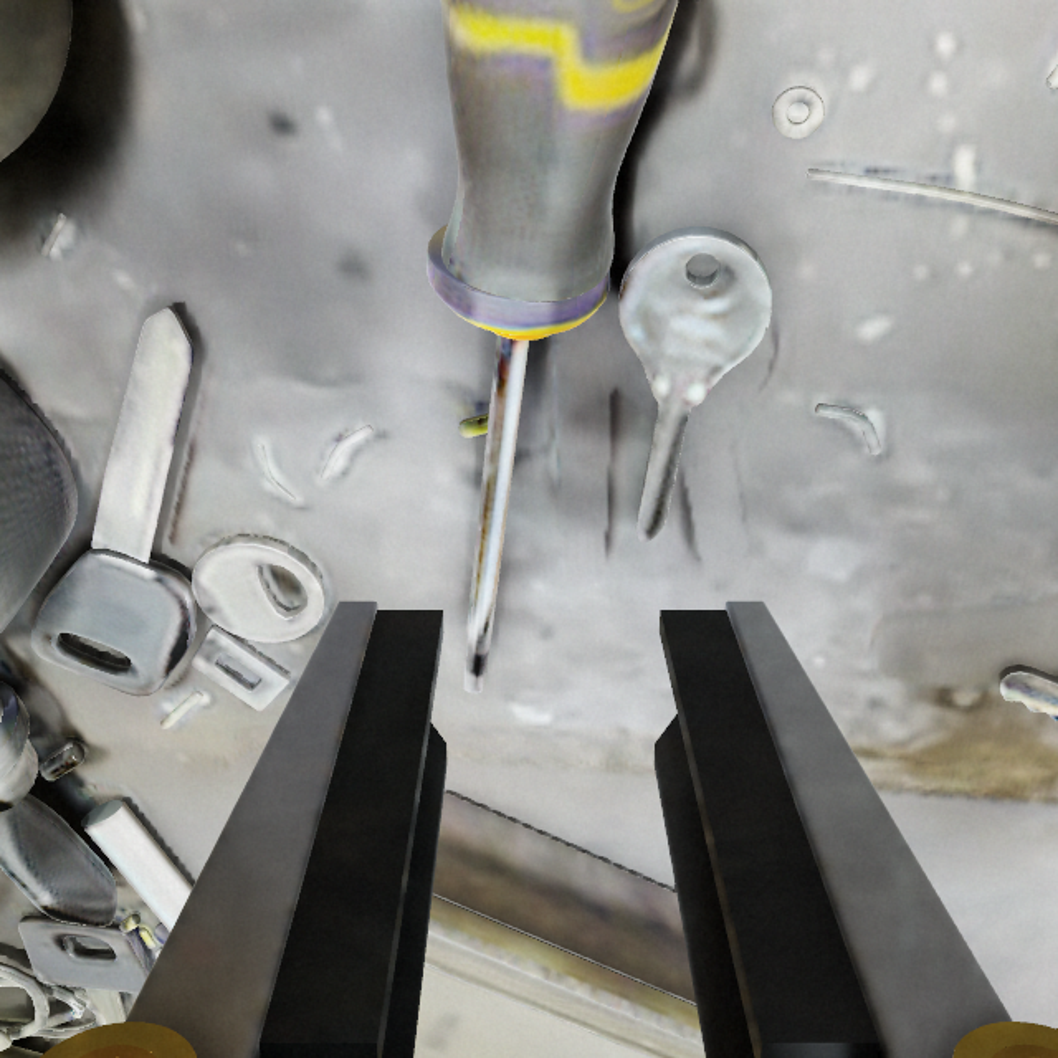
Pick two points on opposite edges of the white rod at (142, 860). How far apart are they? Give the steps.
Physical span ≈ 1.0 cm
Endpoints: (124, 876), (159, 846)
Span in pixels = √((159 - 124)² + (876 - 846)²) = 46 px
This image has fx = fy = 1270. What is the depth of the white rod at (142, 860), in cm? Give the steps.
Distance from the camera = focal length · physical span / span in pixels = 1270 · 1.0 / 46 = 27.6 cm
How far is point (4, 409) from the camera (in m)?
0.202
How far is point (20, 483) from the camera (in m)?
0.201
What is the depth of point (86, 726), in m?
0.258
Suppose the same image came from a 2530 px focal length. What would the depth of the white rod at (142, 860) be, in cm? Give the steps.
Distance from the camera = focal length · physical span / span in pixels = 2530 · 1.0 / 46 = 55.0 cm
